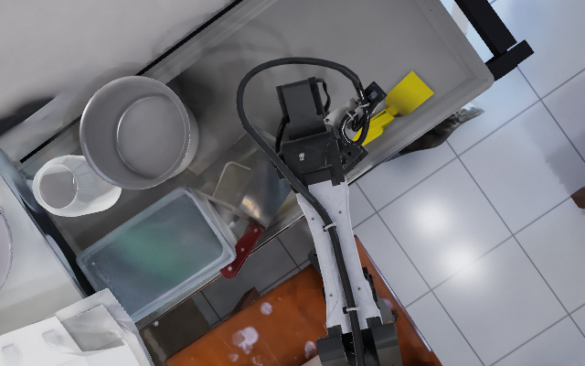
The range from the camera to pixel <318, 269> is 110.6cm.
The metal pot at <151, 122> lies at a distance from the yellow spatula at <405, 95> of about 47.4cm.
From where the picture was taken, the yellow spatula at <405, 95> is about 106.1cm away.
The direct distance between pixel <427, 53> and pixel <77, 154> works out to 68.1cm.
